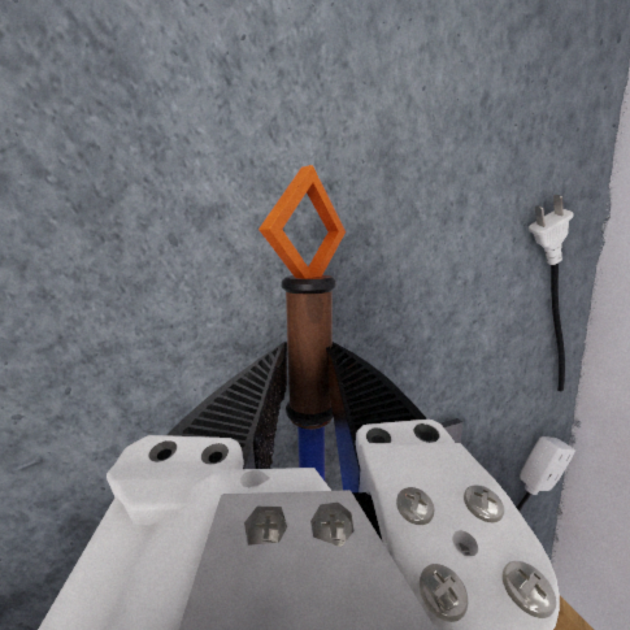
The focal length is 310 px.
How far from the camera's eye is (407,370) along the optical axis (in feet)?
0.711

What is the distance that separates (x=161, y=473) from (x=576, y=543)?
48.6 centimetres

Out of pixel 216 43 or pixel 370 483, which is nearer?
pixel 370 483

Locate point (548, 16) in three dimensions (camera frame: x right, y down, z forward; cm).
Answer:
(13.7, -17.5, 18.3)

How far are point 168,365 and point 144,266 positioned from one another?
5.1 cm

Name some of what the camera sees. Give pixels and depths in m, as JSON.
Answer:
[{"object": "white plug", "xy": [552, 237], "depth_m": 0.217}, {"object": "white socket", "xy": [547, 474], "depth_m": 0.285}]

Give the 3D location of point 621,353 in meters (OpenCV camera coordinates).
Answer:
(0.257, 0.033, 0.260)

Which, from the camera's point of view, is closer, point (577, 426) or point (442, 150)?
point (442, 150)

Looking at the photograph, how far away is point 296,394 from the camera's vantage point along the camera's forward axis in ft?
0.375

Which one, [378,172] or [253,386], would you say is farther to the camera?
[378,172]

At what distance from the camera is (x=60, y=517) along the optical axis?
159mm

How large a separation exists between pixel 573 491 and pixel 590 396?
12.0 centimetres

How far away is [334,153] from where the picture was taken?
0.160 m

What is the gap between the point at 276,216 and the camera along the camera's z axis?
0.305ft

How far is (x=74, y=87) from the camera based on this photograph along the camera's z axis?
0.390 ft

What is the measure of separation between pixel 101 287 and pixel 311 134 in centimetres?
12.3

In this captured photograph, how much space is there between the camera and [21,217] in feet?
0.404

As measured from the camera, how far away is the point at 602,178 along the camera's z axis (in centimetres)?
23.5
